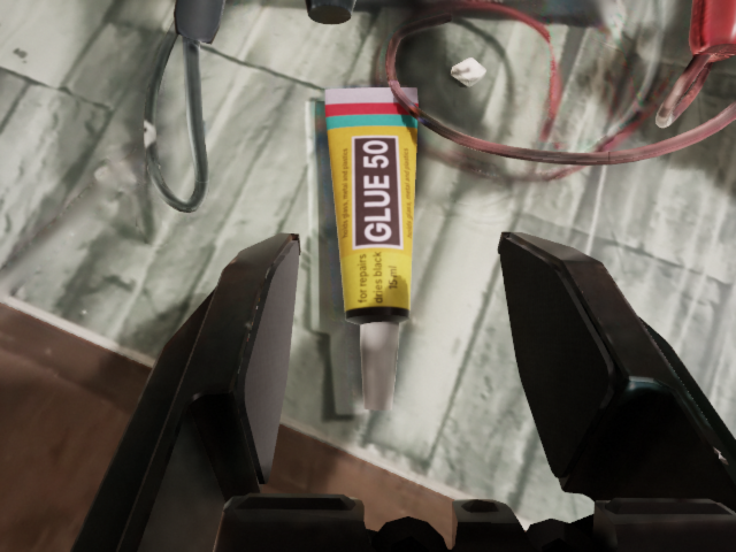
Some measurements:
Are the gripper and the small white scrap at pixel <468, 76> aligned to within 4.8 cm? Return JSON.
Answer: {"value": true}
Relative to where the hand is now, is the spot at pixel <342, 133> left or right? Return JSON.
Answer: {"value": "left"}
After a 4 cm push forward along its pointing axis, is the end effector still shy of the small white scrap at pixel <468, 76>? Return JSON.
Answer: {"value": true}
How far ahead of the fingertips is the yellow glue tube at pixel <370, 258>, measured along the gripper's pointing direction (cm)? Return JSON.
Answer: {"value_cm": 2.0}
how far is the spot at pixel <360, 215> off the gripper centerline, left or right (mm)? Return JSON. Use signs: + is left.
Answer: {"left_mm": 11}
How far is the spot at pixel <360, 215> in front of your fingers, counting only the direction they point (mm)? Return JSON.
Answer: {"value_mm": 33}
